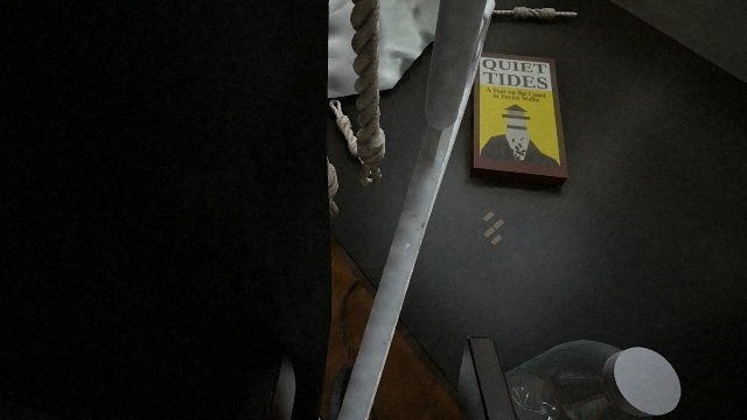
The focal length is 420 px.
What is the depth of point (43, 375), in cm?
5.7
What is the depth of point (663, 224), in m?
0.461
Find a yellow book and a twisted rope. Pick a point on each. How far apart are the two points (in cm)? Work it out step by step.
Yellow book: pixel (525, 99), depth ≈ 52.2 cm
Twisted rope: pixel (369, 76), depth ≈ 17.7 cm
Difference across the image ≈ 20.6 cm
Depth difference = 52.2 - 17.7 = 34.5 cm
Straight-line distance = √(difference across the image² + depth difference²) = √(20.6² + 34.5²) = 40.2 cm
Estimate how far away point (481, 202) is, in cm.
47.5
